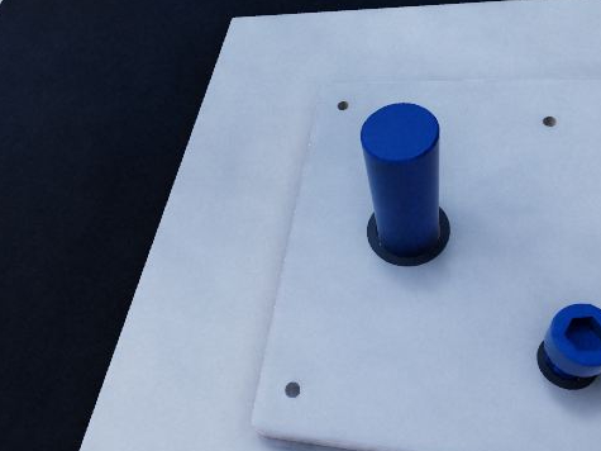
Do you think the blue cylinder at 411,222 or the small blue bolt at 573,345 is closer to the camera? The small blue bolt
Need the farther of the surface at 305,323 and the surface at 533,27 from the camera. The surface at 533,27
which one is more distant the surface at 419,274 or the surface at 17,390 The surface at 17,390
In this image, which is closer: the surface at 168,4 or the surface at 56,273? The surface at 56,273
